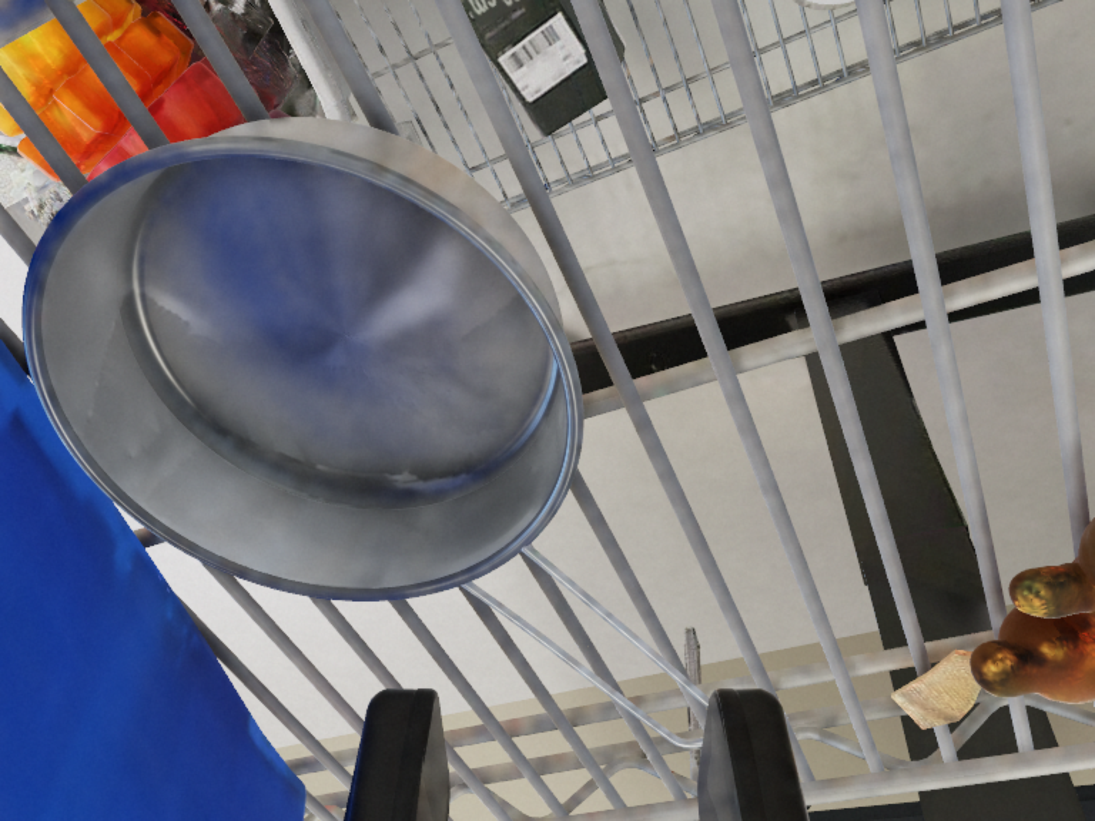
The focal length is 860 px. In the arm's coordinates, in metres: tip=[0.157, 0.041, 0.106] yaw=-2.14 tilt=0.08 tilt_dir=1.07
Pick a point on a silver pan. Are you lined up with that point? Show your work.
Silver pan: at (347, 402)
Where the gripper would land: (600, 346)
Error right in the image ≈ -0.053 m
Error up in the image ≈ -0.016 m
Image right, in the arm's axes = (cos(yaw), sin(yaw)) = (cos(-2.14), sin(-2.14)) = (-0.539, -0.842)
Image up, in the arm's axes = (-sin(yaw), cos(yaw)) = (0.842, -0.539)
Move = error right · image right + error up · image up = -0.053 · (-0.539, -0.842) + (-0.016) · (0.842, -0.539) = (0.015, 0.053) m
Target = tip + move = (0.157, 0.041) + (0.015, 0.053) = (0.172, 0.094) m
Length of the move = √(0.015² + 0.053²) = 0.055 m
Lined up (within 0.02 m)? 0.055 ≥ 0.02, so no
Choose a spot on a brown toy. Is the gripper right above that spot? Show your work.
Brown toy: at (1047, 634)
Where the gripper would land: (600, 346)
Error right in the image ≈ 0.096 m
Error up in the image ≈ -0.053 m
Image right, in the arm's axes = (cos(yaw), sin(yaw)) = (cos(-2.14), sin(-2.14)) = (-0.539, -0.842)
Image up, in the arm's axes = (-sin(yaw), cos(yaw)) = (0.842, -0.539)
Move = error right · image right + error up · image up = 0.096 · (-0.539, -0.842) + (-0.053) · (0.842, -0.539) = (-0.096, -0.052) m
Target = tip + move = (0.157, 0.041) + (-0.096, -0.052) = (0.061, -0.011) m
Length of the move = √((-0.096)² + (-0.052)²) = 0.109 m
Lined up (within 0.02 m)? 0.109 ≥ 0.02, so no
